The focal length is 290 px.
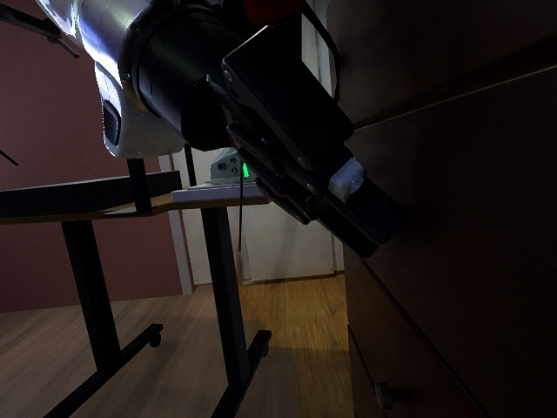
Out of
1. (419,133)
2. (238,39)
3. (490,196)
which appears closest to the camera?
(490,196)

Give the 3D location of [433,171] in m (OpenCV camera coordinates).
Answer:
(0.065, -0.016, 0.123)

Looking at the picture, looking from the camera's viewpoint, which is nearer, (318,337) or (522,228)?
(522,228)

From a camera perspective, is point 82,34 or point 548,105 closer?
point 548,105

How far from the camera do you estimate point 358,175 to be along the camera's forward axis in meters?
0.136

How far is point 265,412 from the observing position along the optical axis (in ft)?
3.691

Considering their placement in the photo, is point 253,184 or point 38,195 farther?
point 38,195

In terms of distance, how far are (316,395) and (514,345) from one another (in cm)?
129.9

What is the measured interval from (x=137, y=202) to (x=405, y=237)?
0.766m

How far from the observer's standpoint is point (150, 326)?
1.609 metres

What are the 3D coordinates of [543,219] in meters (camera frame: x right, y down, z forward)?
(0.066, 0.002, 0.073)

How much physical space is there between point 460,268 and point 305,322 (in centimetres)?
170.0

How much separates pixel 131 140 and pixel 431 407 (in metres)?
0.256

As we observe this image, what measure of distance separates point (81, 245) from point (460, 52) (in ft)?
4.614

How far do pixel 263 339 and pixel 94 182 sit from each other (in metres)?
0.985

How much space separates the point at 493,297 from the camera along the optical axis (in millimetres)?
94

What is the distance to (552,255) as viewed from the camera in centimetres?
7.2

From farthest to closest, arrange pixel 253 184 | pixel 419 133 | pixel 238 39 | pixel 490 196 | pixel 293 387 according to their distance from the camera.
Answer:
pixel 293 387 > pixel 253 184 > pixel 238 39 > pixel 419 133 > pixel 490 196

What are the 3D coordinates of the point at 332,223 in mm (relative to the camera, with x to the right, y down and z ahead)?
(33, 9, 179)

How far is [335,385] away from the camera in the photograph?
121.7 centimetres

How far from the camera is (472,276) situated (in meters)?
0.104

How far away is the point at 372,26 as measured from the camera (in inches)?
6.91

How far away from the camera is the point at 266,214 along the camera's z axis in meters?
2.148
